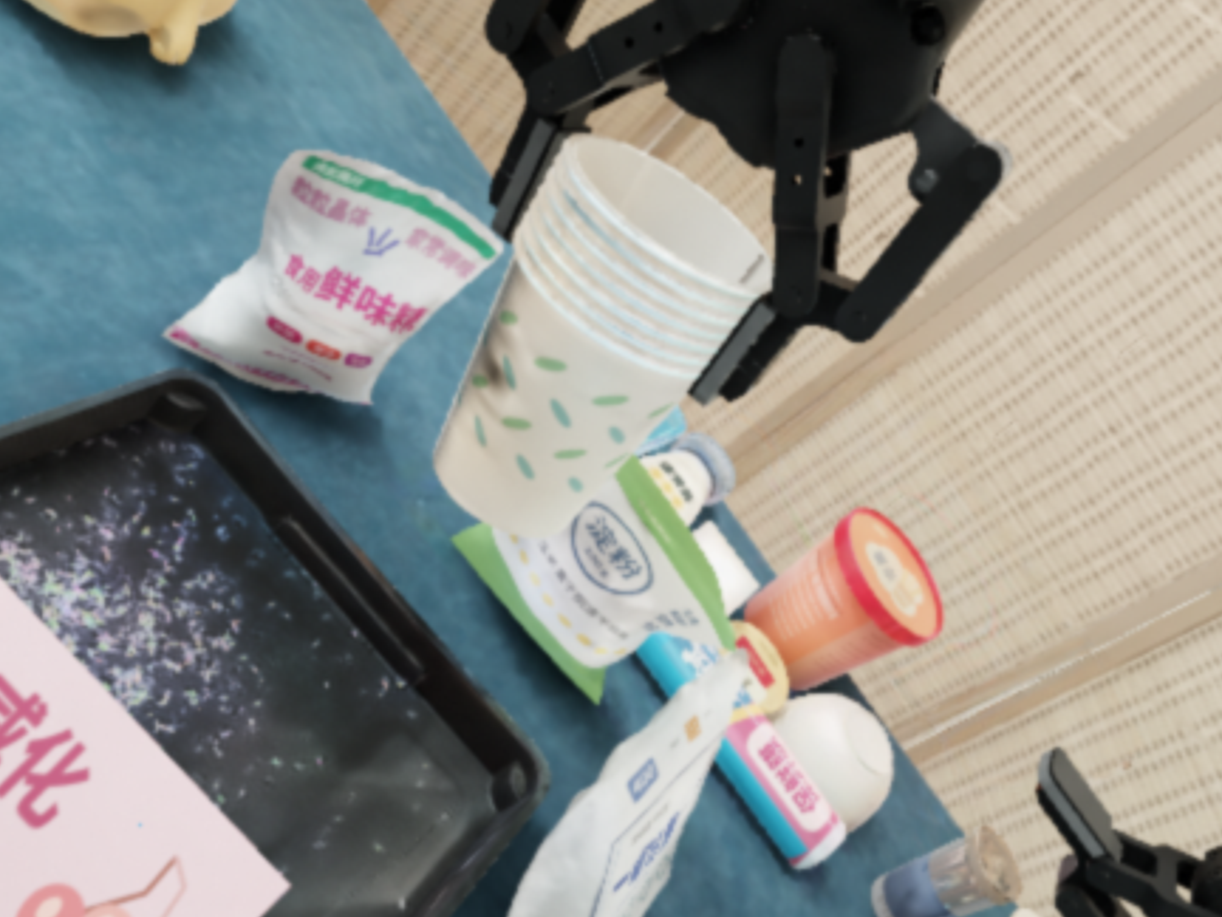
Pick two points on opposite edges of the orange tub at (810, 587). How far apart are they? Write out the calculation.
True span ≈ 8.9 cm
Edge pixels: (785, 572), (847, 670)
Span in the image = √((847 − 785)² + (670 − 572)²) = 116 px
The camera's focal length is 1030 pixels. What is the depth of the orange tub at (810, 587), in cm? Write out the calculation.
Depth = focal length × true span / span in the image = 1030 × 8.9 / 116 = 79.0 cm
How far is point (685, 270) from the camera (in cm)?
27.1
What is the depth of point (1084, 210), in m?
1.27
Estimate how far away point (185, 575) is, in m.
0.48
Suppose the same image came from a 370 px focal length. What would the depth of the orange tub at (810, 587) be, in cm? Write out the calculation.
Depth = focal length × true span / span in the image = 370 × 8.9 / 116 = 28.4 cm
